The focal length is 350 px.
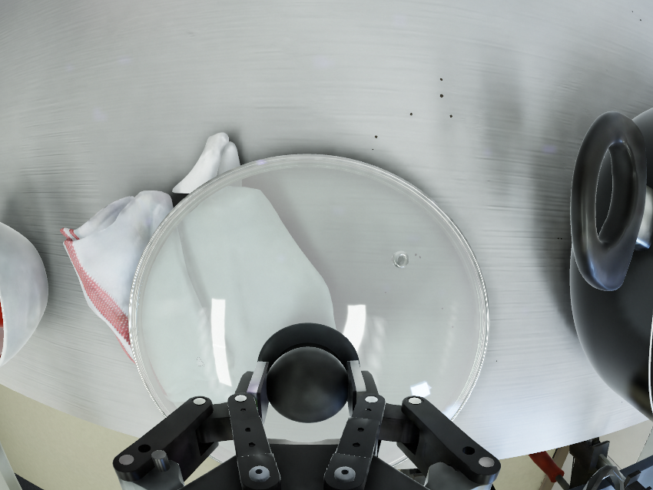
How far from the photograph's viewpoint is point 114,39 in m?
0.215

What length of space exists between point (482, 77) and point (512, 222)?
10.4 centimetres

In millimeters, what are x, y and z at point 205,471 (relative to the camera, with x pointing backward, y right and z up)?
(-1299, -530, -1024)

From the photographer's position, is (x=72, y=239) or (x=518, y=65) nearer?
(x=72, y=239)

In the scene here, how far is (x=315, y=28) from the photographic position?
0.211m

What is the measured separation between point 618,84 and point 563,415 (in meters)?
0.291

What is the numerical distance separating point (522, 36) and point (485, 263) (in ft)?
0.573

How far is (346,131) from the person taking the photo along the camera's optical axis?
0.722 feet

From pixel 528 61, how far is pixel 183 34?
259 mm

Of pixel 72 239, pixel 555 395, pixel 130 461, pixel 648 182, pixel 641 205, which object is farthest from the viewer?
pixel 555 395

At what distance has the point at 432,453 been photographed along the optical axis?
0.389ft

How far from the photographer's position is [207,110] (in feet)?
0.725

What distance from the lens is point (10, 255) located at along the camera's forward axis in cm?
18.4

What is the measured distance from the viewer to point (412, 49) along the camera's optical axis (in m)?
0.211

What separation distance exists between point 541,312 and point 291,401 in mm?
192

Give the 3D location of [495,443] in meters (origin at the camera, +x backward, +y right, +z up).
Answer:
(-0.247, 0.145, -0.171)

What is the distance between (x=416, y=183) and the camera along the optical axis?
0.223 m

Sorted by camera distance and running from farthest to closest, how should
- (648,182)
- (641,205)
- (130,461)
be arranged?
(648,182), (641,205), (130,461)

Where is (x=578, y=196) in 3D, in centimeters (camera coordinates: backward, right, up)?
(-11.2, 9.8, 1.7)

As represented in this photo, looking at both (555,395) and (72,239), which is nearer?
(72,239)

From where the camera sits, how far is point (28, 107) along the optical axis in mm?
223

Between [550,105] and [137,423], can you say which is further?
[137,423]

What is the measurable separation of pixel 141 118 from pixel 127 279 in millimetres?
117
